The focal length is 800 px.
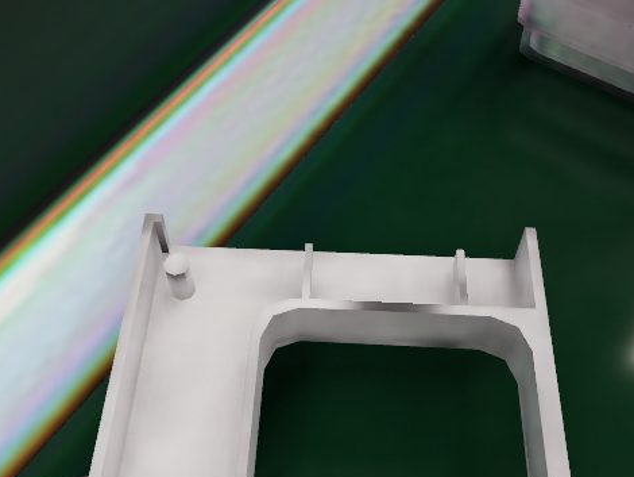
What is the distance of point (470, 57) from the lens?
0.21 metres

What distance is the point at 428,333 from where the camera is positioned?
0.13 meters

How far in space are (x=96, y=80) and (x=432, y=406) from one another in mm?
125

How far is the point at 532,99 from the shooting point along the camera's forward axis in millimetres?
201

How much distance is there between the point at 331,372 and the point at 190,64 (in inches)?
3.96

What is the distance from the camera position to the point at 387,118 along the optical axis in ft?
0.65

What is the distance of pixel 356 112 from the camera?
0.20 m

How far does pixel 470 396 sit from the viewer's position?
0.16 metres

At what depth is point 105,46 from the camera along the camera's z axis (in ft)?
0.72

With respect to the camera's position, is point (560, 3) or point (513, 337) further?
point (560, 3)

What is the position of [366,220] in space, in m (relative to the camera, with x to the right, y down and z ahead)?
(0.011, -0.004, 0.180)

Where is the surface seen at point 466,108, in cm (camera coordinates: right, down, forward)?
(3.7, -3.2, 20.0)

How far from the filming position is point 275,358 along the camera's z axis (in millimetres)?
161

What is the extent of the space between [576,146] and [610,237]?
1.04 inches

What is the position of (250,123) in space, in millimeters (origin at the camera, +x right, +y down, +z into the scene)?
(-17, -29, 198)

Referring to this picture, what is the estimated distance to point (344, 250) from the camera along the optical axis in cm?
17.6

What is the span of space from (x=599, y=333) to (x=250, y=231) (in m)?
0.08

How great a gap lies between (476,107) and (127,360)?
11.8 centimetres

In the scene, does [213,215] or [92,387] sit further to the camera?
[213,215]

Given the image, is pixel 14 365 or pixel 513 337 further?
pixel 14 365

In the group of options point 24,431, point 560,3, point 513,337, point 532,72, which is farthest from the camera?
point 532,72

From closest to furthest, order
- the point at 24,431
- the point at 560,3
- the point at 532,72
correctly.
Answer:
the point at 24,431, the point at 560,3, the point at 532,72

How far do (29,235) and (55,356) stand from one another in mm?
33
